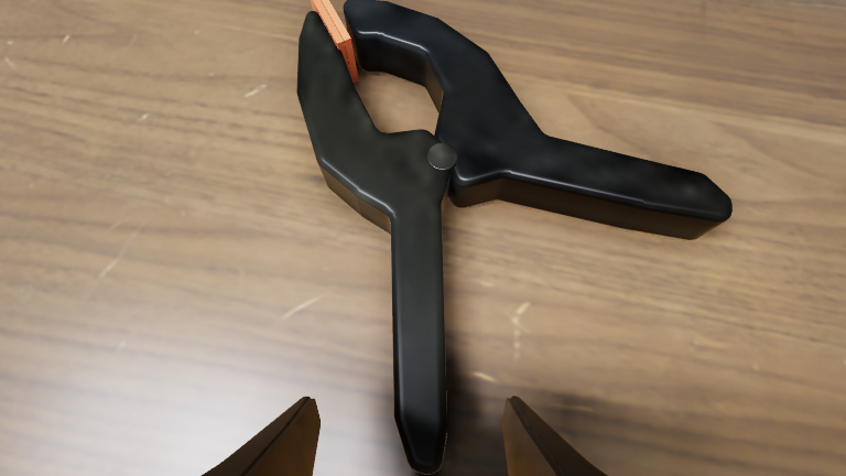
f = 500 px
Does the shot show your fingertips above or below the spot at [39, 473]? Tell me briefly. The fingertips appear above the spot at [39, 473] in the shot.
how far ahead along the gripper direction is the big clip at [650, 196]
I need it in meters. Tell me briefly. Approx. 0.064 m.
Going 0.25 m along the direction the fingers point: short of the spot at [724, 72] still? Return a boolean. false
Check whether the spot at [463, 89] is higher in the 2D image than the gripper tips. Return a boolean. True.
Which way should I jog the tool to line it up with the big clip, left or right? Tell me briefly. Hmm, right.
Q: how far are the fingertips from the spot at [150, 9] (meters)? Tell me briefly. About 0.197 m straight-line.
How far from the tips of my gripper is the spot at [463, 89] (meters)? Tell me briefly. About 0.106 m straight-line.
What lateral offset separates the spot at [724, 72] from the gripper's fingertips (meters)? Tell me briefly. Roughly 0.123 m to the right.
